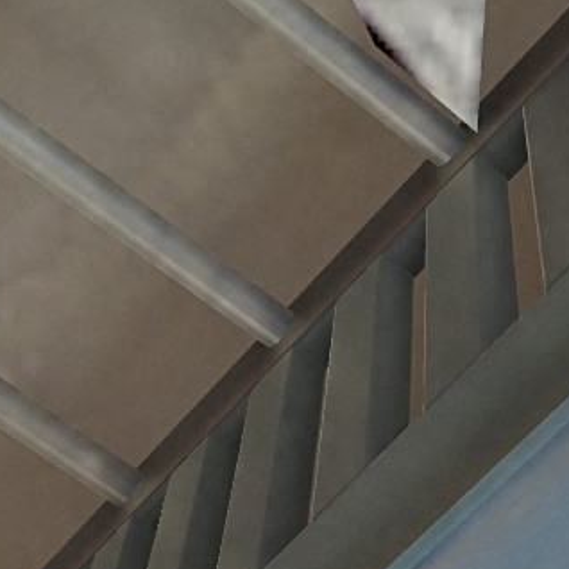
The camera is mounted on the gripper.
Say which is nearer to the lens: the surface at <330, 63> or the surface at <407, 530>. Looks like the surface at <407, 530>.
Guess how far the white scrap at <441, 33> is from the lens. Estimated at 0.203 m.
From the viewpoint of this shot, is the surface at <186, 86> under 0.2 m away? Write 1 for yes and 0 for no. 0
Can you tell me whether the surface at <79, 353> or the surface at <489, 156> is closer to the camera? The surface at <489, 156> is in front.
